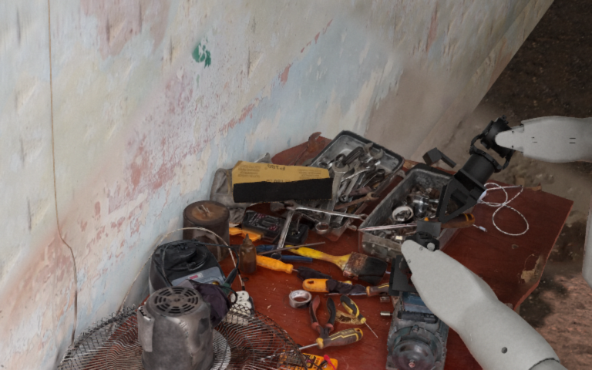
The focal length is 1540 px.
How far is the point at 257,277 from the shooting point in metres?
3.152

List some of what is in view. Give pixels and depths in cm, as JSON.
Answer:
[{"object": "paint brush", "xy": [348, 263], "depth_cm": 317.3}, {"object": "sandpaper sheet", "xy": [244, 177], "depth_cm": 330.6}, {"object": "small brown bottle", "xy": [244, 255], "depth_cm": 313.8}, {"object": "wire cage fan", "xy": [166, 321], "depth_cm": 263.2}, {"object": "red black pliers", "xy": [323, 332], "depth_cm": 297.8}]

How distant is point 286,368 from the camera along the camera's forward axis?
9.398ft

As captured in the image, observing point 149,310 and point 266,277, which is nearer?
point 149,310

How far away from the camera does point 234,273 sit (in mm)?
2947

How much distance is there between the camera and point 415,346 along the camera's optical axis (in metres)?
2.812

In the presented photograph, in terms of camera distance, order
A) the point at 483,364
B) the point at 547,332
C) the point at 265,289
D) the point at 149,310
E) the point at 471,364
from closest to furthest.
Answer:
the point at 483,364 → the point at 149,310 → the point at 471,364 → the point at 265,289 → the point at 547,332

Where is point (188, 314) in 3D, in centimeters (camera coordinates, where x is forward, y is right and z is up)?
(264.1, -18.4, -22.1)

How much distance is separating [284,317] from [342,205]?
0.359m

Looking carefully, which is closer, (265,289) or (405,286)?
(405,286)

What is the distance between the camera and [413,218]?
129.56 inches

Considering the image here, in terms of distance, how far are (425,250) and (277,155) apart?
1.053 m

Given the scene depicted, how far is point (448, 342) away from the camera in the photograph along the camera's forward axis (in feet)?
9.790

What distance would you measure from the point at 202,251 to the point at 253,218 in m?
0.268

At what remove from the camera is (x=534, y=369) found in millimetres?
2408

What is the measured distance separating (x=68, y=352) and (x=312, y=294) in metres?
0.544

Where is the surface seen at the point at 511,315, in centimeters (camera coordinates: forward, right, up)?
(247.9, 34.6, -21.0)

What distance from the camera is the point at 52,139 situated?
255.9 cm
